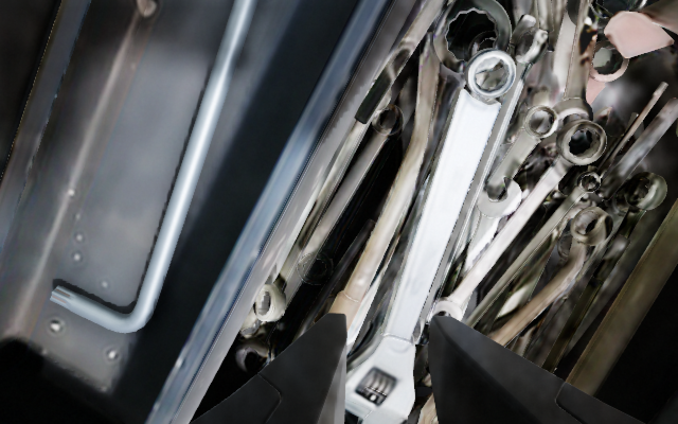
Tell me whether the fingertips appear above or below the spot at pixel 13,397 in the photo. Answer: above
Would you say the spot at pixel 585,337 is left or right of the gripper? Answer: right
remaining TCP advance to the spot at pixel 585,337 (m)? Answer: 0.190 metres
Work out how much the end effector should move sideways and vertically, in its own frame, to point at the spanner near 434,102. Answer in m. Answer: right: 0.038 metres; up: 0.039 metres
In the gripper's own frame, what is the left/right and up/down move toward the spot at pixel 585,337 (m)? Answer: right: 0.142 metres; down: 0.104 metres
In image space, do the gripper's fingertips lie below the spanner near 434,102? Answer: yes
